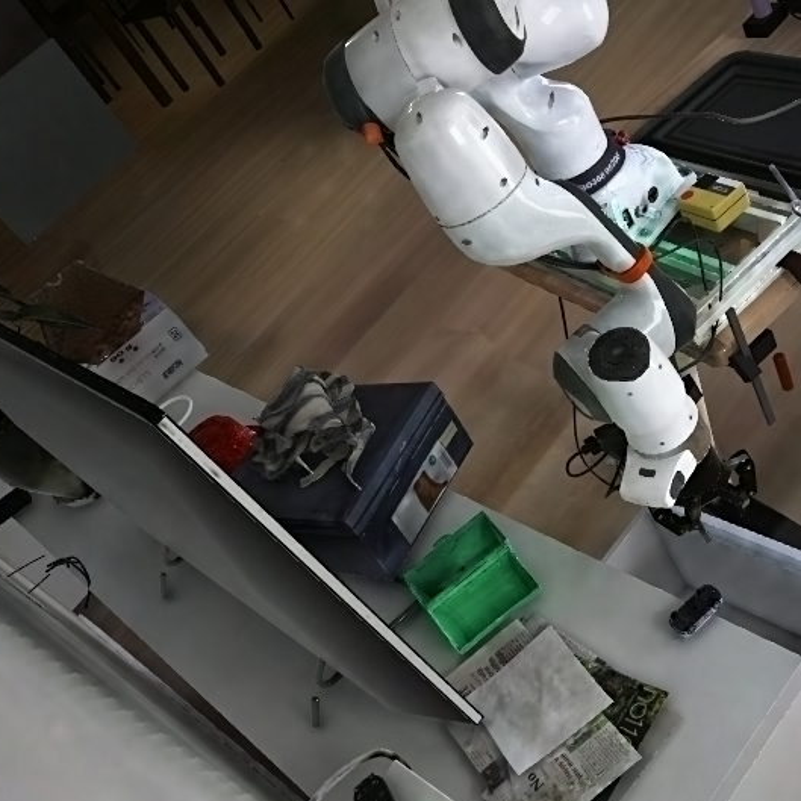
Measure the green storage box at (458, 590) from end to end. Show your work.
Real size ≈ 13.8 cm
Opposite edges: (428, 613), (512, 549)
Size in the image = sqrt((512 - 428)^2 + (613 - 549)^2) = 106 px
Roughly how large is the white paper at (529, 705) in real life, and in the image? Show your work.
Real size ≈ 13.4 cm
Opposite edges: (492, 737), (581, 663)
Size in the image = sqrt((581 - 492)^2 + (737 - 663)^2) = 116 px
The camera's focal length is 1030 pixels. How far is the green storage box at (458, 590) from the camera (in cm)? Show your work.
Distance from the camera = focal length * real size / size in the image = 1030 * 13.8 / 106 = 134.1 cm
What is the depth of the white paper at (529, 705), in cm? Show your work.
Distance from the camera = focal length * real size / size in the image = 1030 * 13.4 / 116 = 119.0 cm
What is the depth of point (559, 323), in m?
2.759
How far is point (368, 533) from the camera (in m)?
1.430
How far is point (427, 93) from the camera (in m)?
1.006
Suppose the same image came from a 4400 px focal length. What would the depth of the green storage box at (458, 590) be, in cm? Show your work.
Distance from the camera = focal length * real size / size in the image = 4400 * 13.8 / 106 = 572.8 cm
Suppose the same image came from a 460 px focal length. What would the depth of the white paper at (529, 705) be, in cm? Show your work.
Distance from the camera = focal length * real size / size in the image = 460 * 13.4 / 116 = 53.1 cm
